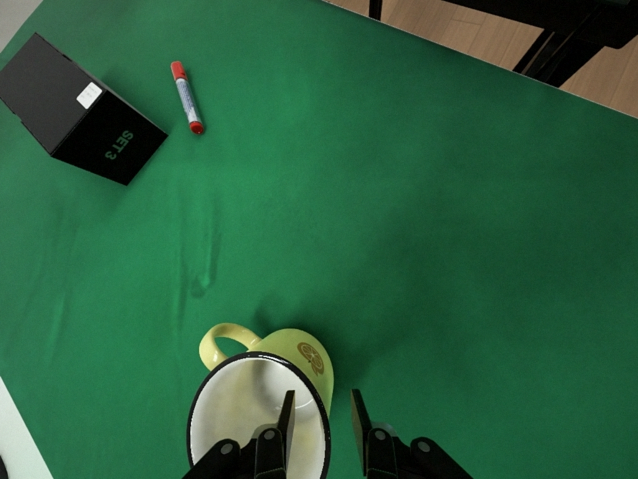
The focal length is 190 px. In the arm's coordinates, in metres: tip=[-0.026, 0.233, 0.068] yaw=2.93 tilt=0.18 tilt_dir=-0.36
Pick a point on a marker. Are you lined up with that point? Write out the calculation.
Marker: at (184, 95)
Going straight down, the gripper lands at: (331, 366)
Gap right in the picture ≈ -0.208 m
Gap up in the picture ≈ 0.343 m
Picture right, in the arm's axes = (cos(yaw), sin(yaw)) = (cos(2.93), sin(2.93)) = (-0.978, 0.210)
Picture up, in the arm's axes = (-sin(yaw), cos(yaw)) = (-0.210, -0.978)
Move = gap right * picture right + gap up * picture up = -0.208 * (-0.978, 0.210) + 0.343 * (-0.210, -0.978) = (0.131, -0.379) m
New position = tip + move = (-0.026, 0.233) + (0.131, -0.379) = (0.105, -0.146) m
Distance to move = sqrt(0.131^2 + (-0.379)^2) = 0.401 m
Lined up (within 0.02 m)? 0.401 >= 0.02, so no
